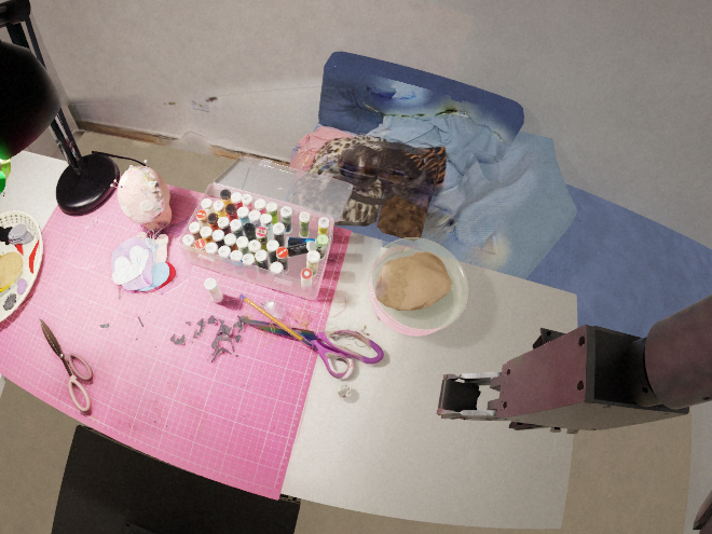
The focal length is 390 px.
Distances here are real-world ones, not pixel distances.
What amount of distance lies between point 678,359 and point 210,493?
87.2 centimetres

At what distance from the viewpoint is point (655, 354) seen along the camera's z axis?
5.45 inches

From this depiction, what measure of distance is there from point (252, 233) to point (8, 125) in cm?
39.6

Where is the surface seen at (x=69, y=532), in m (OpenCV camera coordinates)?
(-0.670, 0.632, 0.593)

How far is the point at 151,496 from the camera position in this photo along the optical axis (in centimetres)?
68.4

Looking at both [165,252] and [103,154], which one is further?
[103,154]

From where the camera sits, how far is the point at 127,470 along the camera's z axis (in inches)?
27.54

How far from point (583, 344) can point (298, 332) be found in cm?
46.2

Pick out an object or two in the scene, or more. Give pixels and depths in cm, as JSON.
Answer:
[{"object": "rainbow blade purple scissors", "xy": [324, 334], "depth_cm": 58.7}, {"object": "pink pincushion", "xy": [137, 191], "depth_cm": 52.2}, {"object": "white woven basket", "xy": [30, 221], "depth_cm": 59.0}]

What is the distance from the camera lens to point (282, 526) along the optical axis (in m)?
0.70

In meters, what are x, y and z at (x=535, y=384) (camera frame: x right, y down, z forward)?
(0.104, 0.068, 0.204)

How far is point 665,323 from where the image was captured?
0.466 ft

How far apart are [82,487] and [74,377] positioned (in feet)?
1.39

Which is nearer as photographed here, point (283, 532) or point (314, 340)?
point (314, 340)

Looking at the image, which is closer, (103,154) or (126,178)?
(126,178)

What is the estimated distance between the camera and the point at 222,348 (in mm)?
561

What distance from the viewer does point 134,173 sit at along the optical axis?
1.711 ft

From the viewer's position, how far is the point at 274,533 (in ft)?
2.28
